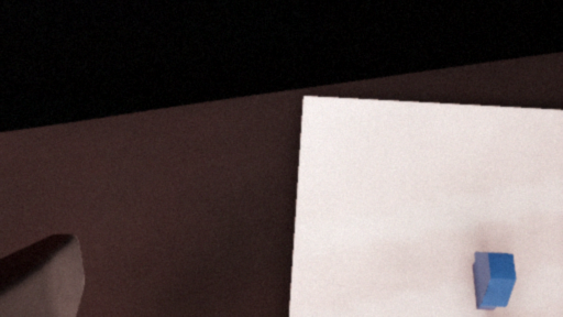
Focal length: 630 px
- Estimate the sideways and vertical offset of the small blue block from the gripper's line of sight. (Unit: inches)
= right by 3, down by 3
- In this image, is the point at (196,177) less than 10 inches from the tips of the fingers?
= yes
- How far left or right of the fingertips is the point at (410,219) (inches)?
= right by 2
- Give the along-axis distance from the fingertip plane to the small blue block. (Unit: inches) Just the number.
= 4
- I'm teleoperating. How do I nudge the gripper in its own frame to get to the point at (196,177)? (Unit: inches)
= left by 2, down by 2, forward by 6
